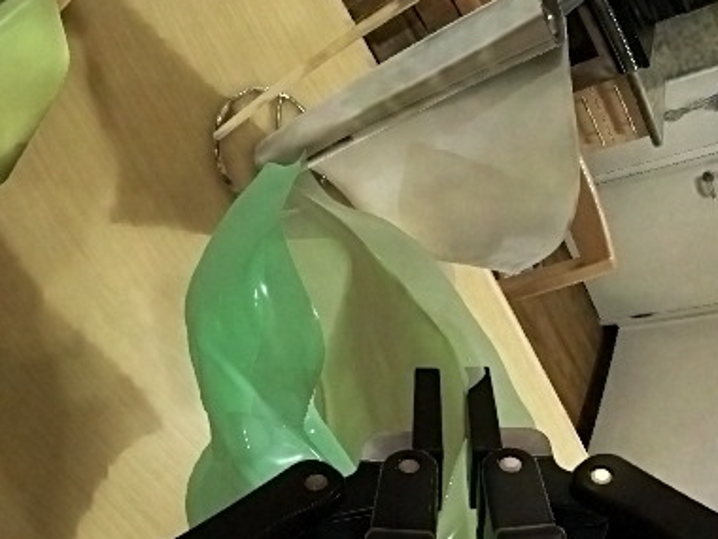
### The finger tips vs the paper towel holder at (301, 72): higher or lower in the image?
lower

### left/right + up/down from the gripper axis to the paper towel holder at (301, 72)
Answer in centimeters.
left by 9.0 cm; up by 9.8 cm

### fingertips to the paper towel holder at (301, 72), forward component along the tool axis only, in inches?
7.8 in

